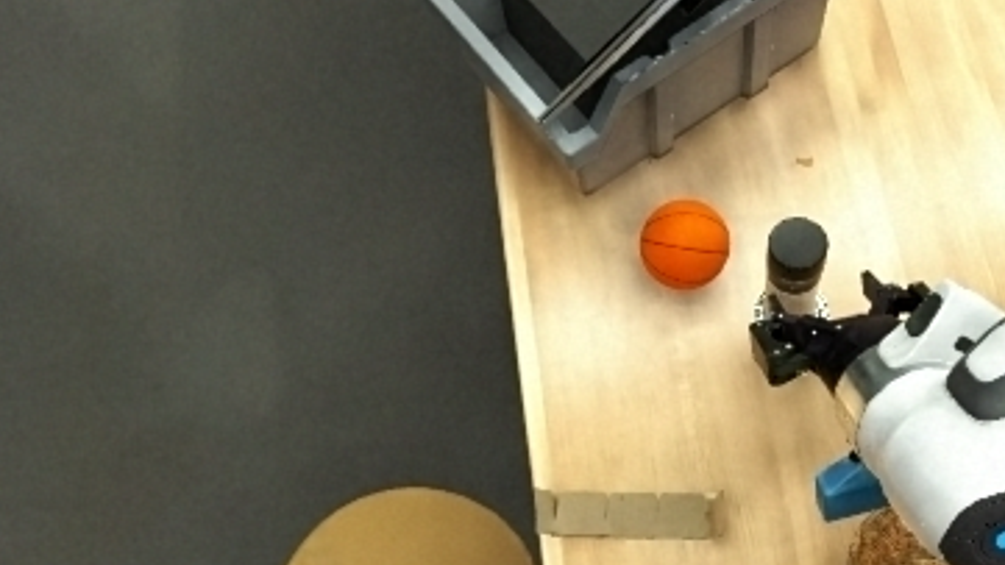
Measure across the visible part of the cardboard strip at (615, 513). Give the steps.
Actual span ≈ 16.8 cm
Endpoints: (537, 512), (720, 515)
Span in the image = √((720 - 537)² + (515 - 512)²) = 183 px
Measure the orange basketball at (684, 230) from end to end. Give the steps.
Actual span ≈ 8.6 cm
Endpoints: (684, 197), (684, 289)
Span in the image = 289 - 197 = 92 px
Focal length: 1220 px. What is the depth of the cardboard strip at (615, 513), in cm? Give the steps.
Distance = focal length · actual span / span in the image = 1220 · 16.8 / 183 = 112.0 cm
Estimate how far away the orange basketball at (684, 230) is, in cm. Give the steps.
Distance = focal length · actual span / span in the image = 1220 · 8.6 / 92 = 114.0 cm
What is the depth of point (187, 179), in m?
2.58
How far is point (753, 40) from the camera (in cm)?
118.7
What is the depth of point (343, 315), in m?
2.41
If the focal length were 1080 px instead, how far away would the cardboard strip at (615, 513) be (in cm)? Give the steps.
Distance = focal length · actual span / span in the image = 1080 · 16.8 / 183 = 99.1 cm
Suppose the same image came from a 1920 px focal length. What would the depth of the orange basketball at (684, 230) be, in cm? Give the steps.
Distance = focal length · actual span / span in the image = 1920 · 8.6 / 92 = 179.5 cm
